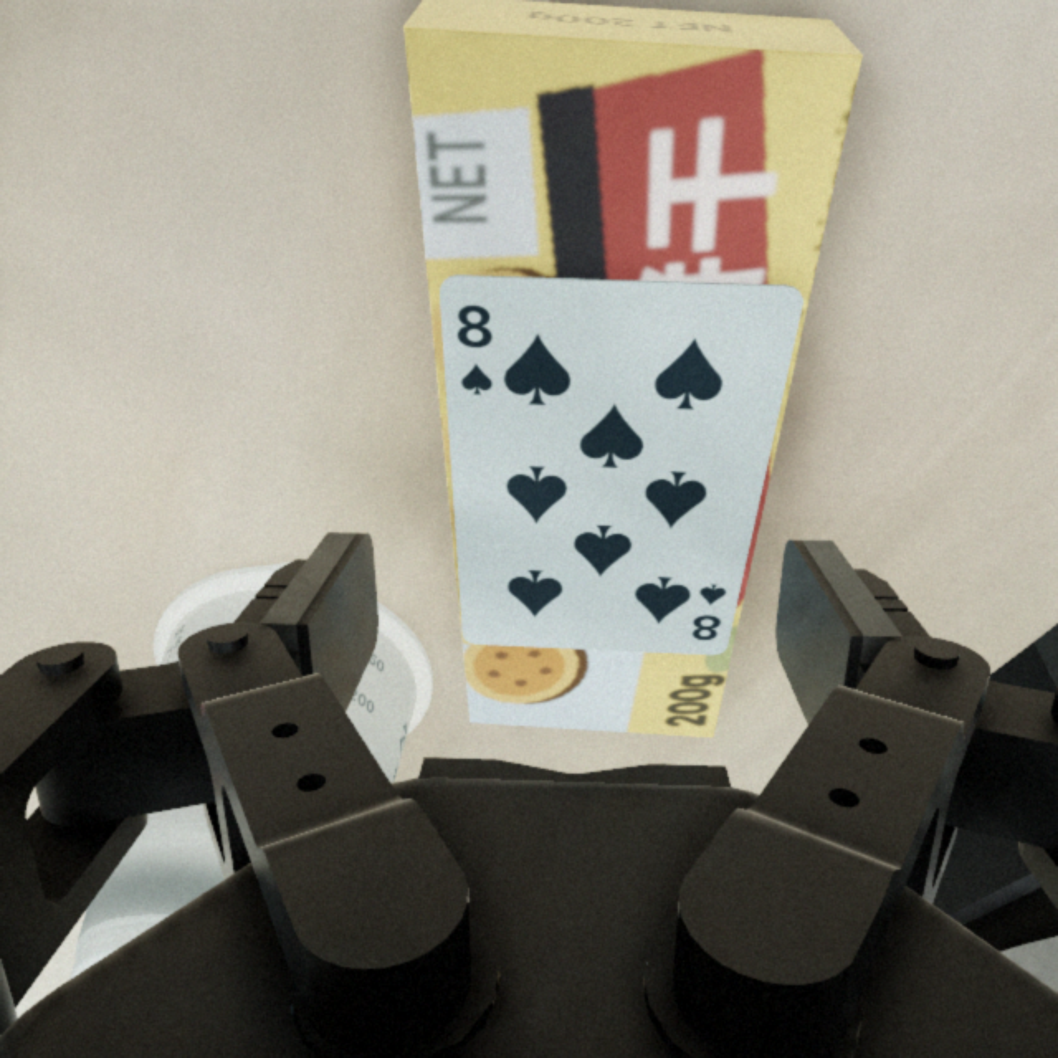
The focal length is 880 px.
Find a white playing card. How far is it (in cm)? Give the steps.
Location: (607, 475)
Edge pixels: (451, 460), (766, 470)
Apparent size = √((766 − 451)² + (470 − 460)²) = 315 px
Actual size ≈ 5.7 cm
Depth = focal length × actual size / apparent size = 880 × 5.7 / 315 = 15.9 cm
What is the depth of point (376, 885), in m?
0.062
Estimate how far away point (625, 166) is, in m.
0.128
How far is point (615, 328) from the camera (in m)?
0.142
